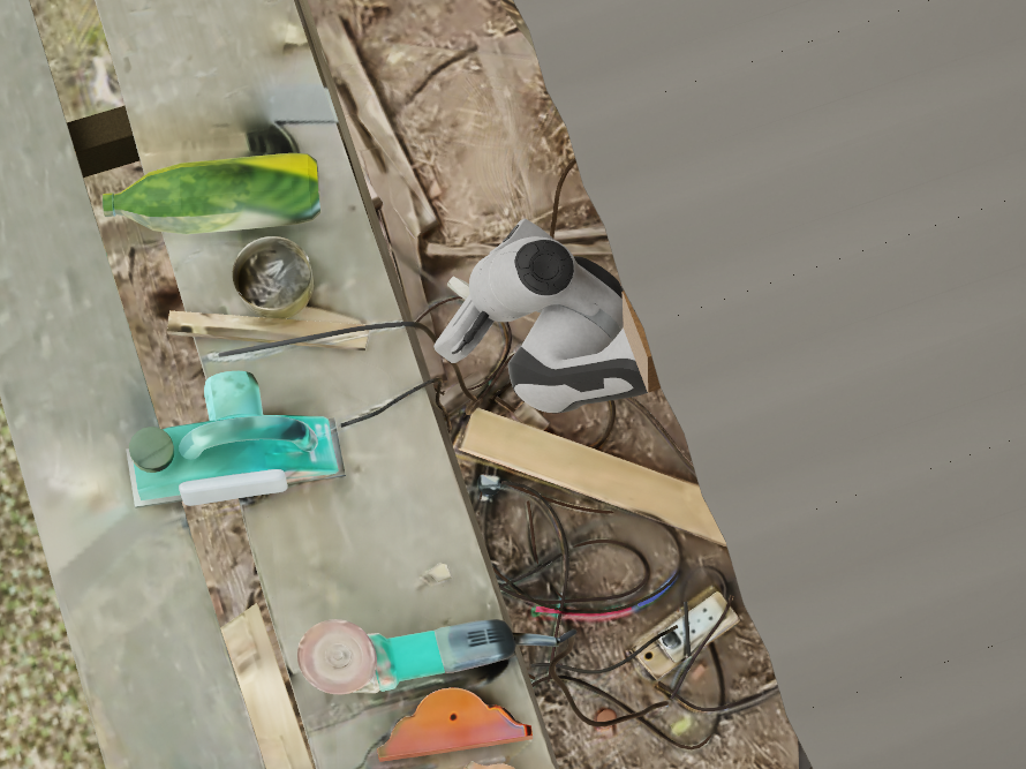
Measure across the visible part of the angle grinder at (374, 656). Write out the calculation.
Actual size ≈ 27.4 cm
Opposite edges: (297, 656), (510, 656)
Size in pixels = 510 - 297 = 213 px
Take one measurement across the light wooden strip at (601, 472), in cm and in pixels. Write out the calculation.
Actual size ≈ 7.6 cm
Opposite edges: (592, 497), (608, 454)
Size in pixels = √((608 - 592)² + (497 - 454)²) = 46 px
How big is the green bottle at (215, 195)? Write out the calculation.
Actual size ≈ 26.8 cm
Opposite edges: (122, 204), (319, 186)
Size in pixels = √((319 - 122)² + (204 - 186)²) = 198 px
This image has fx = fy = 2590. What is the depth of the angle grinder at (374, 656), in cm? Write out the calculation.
Distance = focal length · actual size / size in pixels = 2590 · 27.4 / 213 = 333.2 cm
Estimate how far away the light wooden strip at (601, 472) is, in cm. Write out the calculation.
Distance = focal length · actual size / size in pixels = 2590 · 7.6 / 46 = 427.9 cm
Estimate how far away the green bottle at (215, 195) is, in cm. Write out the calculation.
Distance = focal length · actual size / size in pixels = 2590 · 26.8 / 198 = 350.6 cm
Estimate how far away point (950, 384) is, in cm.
167.4
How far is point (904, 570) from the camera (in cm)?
163.7
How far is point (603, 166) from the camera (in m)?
1.746
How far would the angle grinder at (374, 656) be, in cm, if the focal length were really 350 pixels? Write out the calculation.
Distance = focal length · actual size / size in pixels = 350 · 27.4 / 213 = 45.0 cm
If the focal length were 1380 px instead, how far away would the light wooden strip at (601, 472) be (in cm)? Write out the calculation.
Distance = focal length · actual size / size in pixels = 1380 · 7.6 / 46 = 228.0 cm
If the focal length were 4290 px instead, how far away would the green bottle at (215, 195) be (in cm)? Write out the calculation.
Distance = focal length · actual size / size in pixels = 4290 · 26.8 / 198 = 580.7 cm
